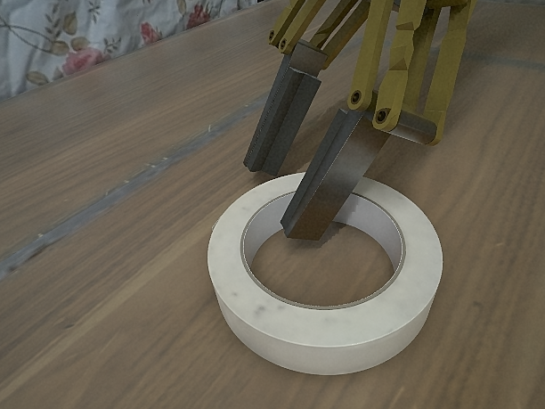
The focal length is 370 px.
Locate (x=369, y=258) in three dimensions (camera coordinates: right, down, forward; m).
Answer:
(0.054, 0.030, 0.203)

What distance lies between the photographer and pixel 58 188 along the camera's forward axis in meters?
0.279

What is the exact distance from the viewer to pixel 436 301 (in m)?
0.179

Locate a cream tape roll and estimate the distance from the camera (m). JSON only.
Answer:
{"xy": [401, 223], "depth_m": 0.187}

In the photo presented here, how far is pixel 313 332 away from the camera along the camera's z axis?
14.6 centimetres

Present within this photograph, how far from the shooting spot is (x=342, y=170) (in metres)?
0.171

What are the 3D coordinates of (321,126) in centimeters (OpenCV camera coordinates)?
(4.2, -6.6, 31.4)

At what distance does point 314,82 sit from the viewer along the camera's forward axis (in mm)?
214

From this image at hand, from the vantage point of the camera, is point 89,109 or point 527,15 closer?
point 89,109

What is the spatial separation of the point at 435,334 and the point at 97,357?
15.7cm

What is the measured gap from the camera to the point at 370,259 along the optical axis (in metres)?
0.202

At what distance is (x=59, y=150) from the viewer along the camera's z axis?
12.69 inches

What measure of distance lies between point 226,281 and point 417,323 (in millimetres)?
85

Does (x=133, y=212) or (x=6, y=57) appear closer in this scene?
(x=133, y=212)

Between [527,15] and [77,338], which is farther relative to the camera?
[527,15]

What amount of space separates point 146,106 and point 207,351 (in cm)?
28.1

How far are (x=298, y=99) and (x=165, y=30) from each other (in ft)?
1.392

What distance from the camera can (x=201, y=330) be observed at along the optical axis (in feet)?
0.587
